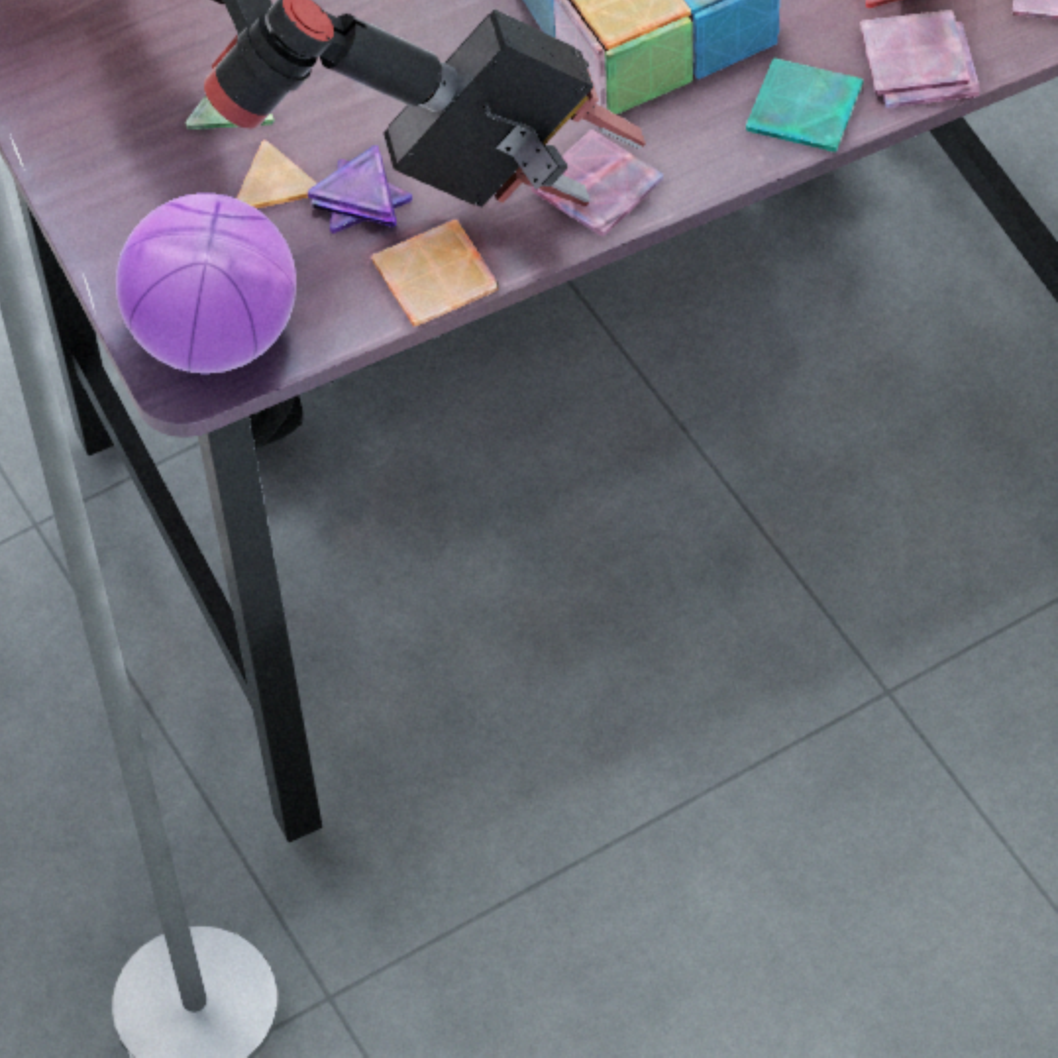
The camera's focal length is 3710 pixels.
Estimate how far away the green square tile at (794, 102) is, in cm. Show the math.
Real size ≈ 7.4 cm
Edge pixels: (759, 94), (849, 115)
Size in pixels = √((849 - 759)² + (115 - 94)²) = 92 px
Distance from the camera = focal length · real size / size in pixels = 3710 · 7.4 / 92 = 298.4 cm
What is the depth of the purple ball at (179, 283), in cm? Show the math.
Real size ≈ 13.5 cm
Edge pixels: (115, 283), (295, 283)
Size in pixels = 295 - 115 = 180 px
Distance from the camera = focal length · real size / size in pixels = 3710 · 13.5 / 180 = 278.2 cm
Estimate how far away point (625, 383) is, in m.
3.705
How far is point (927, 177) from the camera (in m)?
3.825
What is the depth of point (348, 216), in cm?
291.2
